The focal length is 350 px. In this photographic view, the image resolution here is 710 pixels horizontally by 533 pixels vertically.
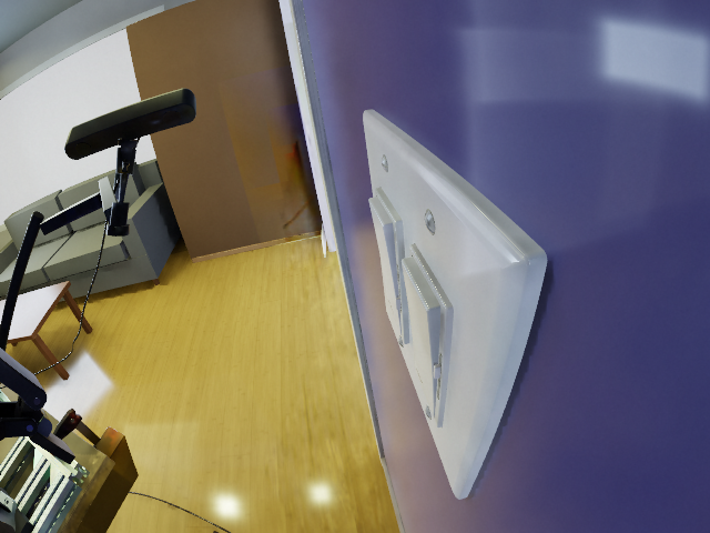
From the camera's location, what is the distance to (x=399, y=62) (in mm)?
97

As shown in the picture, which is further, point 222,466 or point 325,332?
point 325,332

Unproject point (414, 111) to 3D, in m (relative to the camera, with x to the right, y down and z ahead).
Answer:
(0.018, -0.046, 0.098)

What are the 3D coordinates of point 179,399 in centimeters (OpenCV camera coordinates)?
(-86.4, 65.1, 151.0)

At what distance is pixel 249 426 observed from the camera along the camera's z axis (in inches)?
53.63

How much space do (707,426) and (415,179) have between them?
88mm

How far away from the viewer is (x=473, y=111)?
63mm

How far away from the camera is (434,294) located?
0.316 ft

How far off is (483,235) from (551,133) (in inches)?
0.96

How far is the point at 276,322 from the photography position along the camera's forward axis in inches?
75.14

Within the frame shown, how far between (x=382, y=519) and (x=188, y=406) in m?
1.03

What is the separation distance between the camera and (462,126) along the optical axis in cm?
7.0

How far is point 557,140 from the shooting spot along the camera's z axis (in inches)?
1.62

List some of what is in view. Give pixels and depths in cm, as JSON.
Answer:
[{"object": "switch plate", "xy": [482, 301], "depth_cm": 6.8}, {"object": "light switch", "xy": [426, 320], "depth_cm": 9.7}]

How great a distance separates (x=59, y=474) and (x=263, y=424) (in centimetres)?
102.6

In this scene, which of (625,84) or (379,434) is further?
(379,434)

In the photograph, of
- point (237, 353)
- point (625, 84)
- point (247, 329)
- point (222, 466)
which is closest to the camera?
point (625, 84)

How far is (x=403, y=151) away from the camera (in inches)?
4.06
